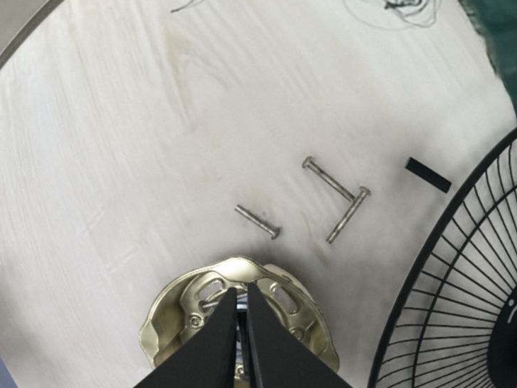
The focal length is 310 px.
Determine the lateral and vertical displacement of the end effector required to align it with the metal screw at pixel (x=337, y=185) in the gripper's own frame.
48 mm right and 23 mm up.

